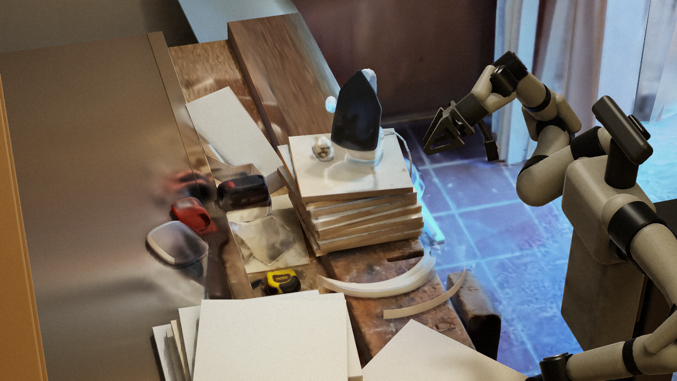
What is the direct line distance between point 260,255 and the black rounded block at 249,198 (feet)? 0.5 feet
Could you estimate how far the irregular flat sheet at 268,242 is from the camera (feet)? 10.3 feet
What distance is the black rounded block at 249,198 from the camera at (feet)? 10.5 feet
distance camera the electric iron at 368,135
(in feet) 9.9 feet
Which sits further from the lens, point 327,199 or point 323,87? point 323,87
